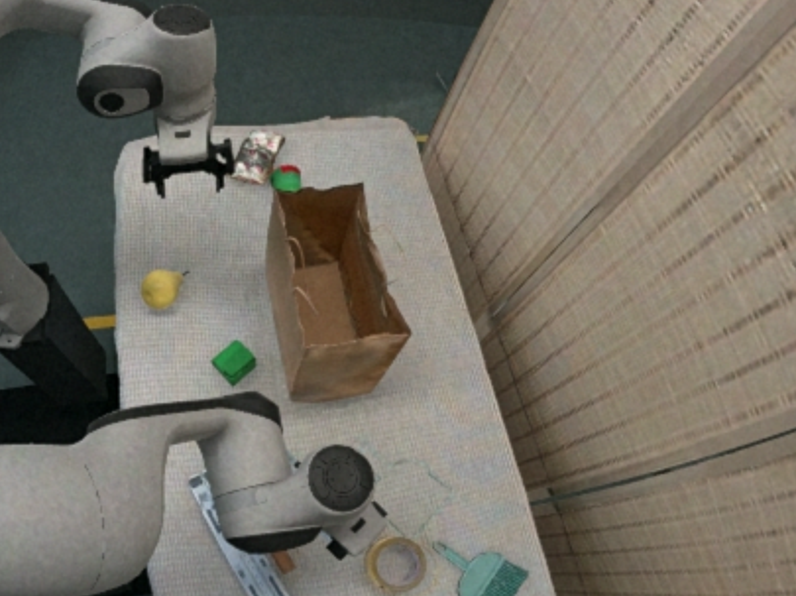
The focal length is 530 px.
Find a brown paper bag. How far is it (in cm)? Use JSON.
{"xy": [327, 268], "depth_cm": 106.7}
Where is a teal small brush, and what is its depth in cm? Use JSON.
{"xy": [476, 583], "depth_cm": 92.2}
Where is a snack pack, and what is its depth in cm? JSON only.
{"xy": [268, 144], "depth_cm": 109.7}
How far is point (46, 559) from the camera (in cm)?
22.7
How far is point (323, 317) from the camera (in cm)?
102.4
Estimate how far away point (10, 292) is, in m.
0.69
